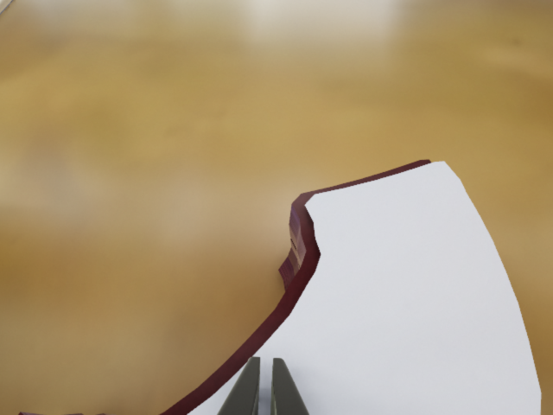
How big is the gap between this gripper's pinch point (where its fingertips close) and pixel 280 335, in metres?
0.01

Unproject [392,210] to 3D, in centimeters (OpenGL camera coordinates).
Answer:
(4.9, -0.1, -13.5)

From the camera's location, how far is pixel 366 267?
0.401 ft

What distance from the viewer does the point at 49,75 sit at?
352 millimetres

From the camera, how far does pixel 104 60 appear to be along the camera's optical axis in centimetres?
36.7

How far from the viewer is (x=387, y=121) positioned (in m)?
0.32

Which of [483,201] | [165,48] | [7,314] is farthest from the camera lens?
[165,48]

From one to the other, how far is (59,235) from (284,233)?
0.606 feet

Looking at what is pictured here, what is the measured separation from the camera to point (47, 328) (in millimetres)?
211

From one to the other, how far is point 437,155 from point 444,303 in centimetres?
21.6

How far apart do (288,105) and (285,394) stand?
0.30 meters

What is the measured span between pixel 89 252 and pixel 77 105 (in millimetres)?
181

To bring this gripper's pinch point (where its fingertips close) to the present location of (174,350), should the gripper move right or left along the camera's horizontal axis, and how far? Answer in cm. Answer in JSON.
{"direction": "left", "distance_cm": 6.5}

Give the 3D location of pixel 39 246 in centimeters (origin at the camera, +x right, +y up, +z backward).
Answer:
(-19.1, -3.2, -24.2)

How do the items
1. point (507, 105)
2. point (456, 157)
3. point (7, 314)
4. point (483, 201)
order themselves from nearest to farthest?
point (7, 314), point (483, 201), point (456, 157), point (507, 105)

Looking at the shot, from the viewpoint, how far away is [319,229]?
130 millimetres

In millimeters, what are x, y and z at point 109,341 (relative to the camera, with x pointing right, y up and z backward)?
(-114, -92, -207)

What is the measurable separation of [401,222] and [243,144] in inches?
7.83

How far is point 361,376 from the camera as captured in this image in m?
0.10

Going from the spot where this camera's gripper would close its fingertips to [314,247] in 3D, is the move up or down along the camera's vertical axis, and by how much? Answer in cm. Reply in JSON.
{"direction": "up", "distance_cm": 3.6}

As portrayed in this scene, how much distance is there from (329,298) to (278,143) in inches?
8.21

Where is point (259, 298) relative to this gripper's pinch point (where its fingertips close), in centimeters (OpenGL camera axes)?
(-0.9, -1.3, -12.5)

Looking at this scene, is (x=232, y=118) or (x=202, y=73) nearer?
(x=232, y=118)

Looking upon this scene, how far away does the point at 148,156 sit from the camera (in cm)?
29.1

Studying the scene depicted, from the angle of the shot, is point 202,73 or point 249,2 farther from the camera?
point 249,2

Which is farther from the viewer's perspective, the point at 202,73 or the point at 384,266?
the point at 202,73

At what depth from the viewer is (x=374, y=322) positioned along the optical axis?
0.369ft
